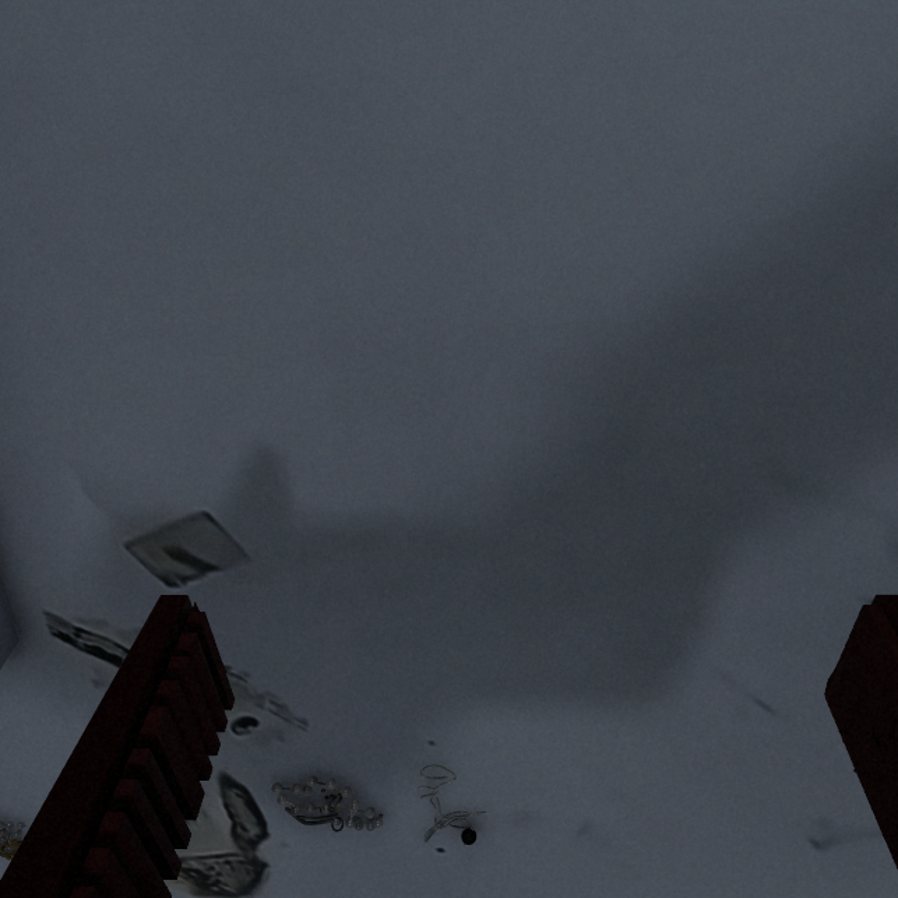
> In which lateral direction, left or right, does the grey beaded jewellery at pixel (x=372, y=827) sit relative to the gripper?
Left for the grey beaded jewellery at pixel (x=372, y=827).
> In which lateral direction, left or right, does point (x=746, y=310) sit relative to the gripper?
Right for point (x=746, y=310).
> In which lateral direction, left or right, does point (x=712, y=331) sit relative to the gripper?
Right for point (x=712, y=331).
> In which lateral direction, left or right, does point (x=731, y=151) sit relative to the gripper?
Right for point (x=731, y=151).
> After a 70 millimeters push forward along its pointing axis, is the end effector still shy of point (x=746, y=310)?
Yes
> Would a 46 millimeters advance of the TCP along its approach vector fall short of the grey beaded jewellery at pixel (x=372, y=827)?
Yes
